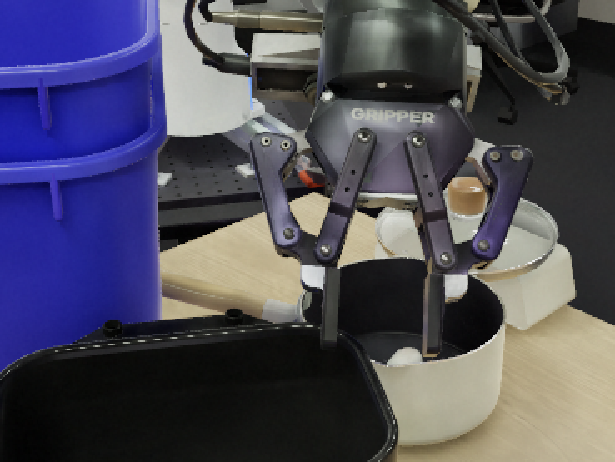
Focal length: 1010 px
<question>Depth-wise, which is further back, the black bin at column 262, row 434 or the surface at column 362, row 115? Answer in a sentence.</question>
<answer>Of the black bin at column 262, row 434 and the surface at column 362, row 115, the one sitting further away is the black bin at column 262, row 434.</answer>
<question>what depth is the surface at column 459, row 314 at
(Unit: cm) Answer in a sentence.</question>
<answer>Measured from the camera, the surface at column 459, row 314 is 88.8 cm away.</answer>
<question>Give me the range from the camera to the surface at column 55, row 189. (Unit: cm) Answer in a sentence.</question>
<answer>In camera coordinates, the surface at column 55, row 189 has a depth of 51.2 cm.</answer>
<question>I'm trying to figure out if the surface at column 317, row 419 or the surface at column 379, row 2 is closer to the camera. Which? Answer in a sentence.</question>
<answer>When the surface at column 317, row 419 and the surface at column 379, row 2 are compared by distance to the camera, the closer is the surface at column 379, row 2.</answer>
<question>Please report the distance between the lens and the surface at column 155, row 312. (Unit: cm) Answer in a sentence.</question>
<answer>The surface at column 155, row 312 is at a depth of 61.0 cm.</answer>
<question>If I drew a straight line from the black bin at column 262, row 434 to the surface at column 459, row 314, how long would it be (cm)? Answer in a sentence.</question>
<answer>The estimated distance from the surface at column 459, row 314 to the black bin at column 262, row 434 is 35.5 cm.</answer>
